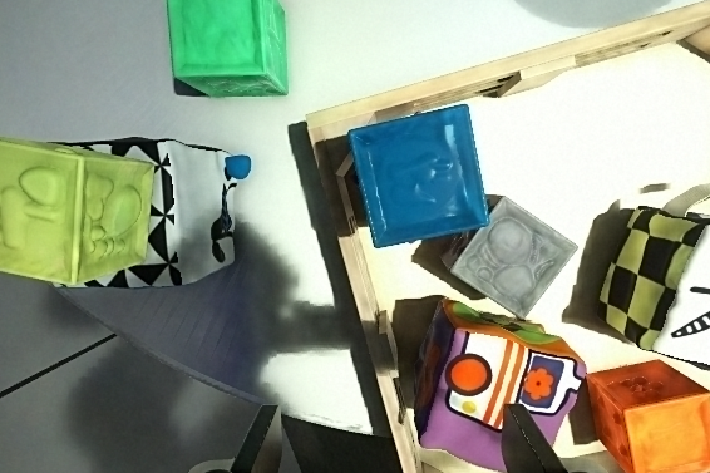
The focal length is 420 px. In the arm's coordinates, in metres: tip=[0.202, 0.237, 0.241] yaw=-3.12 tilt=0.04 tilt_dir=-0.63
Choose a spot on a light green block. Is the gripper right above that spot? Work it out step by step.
Light green block: at (80, 197)
Spot straight below the gripper: (389, 304)
Gap right in the picture: about -0.124 m
Gap up in the picture: about 0.080 m
Picture right, in the arm's axes = (cos(yaw), sin(yaw)) = (cos(-3.12), sin(-3.12)) = (-1.000, -0.022)
Picture up, in the arm's axes = (-sin(yaw), cos(yaw)) = (0.022, -1.000)
Move = gap right * picture right + gap up * picture up = -0.124 * (-1.000, -0.022) + 0.080 * (0.022, -1.000) = (0.126, -0.077) m
New position = tip + move = (0.202, 0.237) + (0.126, -0.077) = (0.328, 0.160) m
Length of the move = sqrt(0.126^2 + (-0.077)^2) = 0.148 m
Lined up (within 0.02 m)? 0.148 >= 0.02, so no
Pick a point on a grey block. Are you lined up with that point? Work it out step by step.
Grey block: at (499, 265)
Spot straight below the gripper: (389, 304)
Gap right in the picture: about 0.065 m
Gap up in the picture: about 0.039 m
Picture right, in the arm's axes = (cos(yaw), sin(yaw)) = (cos(-3.12), sin(-3.12)) = (-1.000, -0.022)
Picture up, in the arm's axes = (-sin(yaw), cos(yaw)) = (0.022, -1.000)
Move = gap right * picture right + gap up * picture up = 0.065 * (-1.000, -0.022) + 0.039 * (0.022, -1.000) = (-0.064, -0.040) m
New position = tip + move = (0.202, 0.237) + (-0.064, -0.040) = (0.138, 0.197) m
Length of the move = sqrt((-0.064)^2 + (-0.040)^2) = 0.075 m
Lined up (within 0.02 m)? 0.075 >= 0.02, so no
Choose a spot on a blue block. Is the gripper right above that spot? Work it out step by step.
Blue block: at (422, 167)
Spot straight below the gripper: (389, 304)
Gap right in the picture: about 0.014 m
Gap up in the picture: about 0.093 m
Picture right, in the arm's axes = (cos(yaw), sin(yaw)) = (cos(-3.12), sin(-3.12)) = (-1.000, -0.022)
Picture up, in the arm's axes = (-sin(yaw), cos(yaw)) = (0.022, -1.000)
Move = gap right * picture right + gap up * picture up = 0.014 * (-1.000, -0.022) + 0.093 * (0.022, -1.000) = (-0.012, -0.093) m
New position = tip + move = (0.202, 0.237) + (-0.012, -0.093) = (0.190, 0.144) m
Length of the move = sqrt((-0.012)^2 + (-0.093)^2) = 0.094 m
Lined up (within 0.02 m)? 0.094 >= 0.02, so no
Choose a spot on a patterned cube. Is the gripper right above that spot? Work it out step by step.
Patterned cube: at (193, 241)
Spot straight below the gripper: (389, 304)
Gap right in the picture: about -0.112 m
Gap up in the picture: about 0.053 m
Picture right, in the arm's axes = (cos(yaw), sin(yaw)) = (cos(-3.12), sin(-3.12)) = (-1.000, -0.022)
Picture up, in the arm's axes = (-sin(yaw), cos(yaw)) = (0.022, -1.000)
Move = gap right * picture right + gap up * picture up = -0.112 * (-1.000, -0.022) + 0.053 * (0.022, -1.000) = (0.113, -0.051) m
New position = tip + move = (0.202, 0.237) + (0.113, -0.051) = (0.315, 0.186) m
Length of the move = sqrt(0.113^2 + (-0.051)^2) = 0.124 m
Lined up (within 0.02 m)? 0.124 >= 0.02, so no
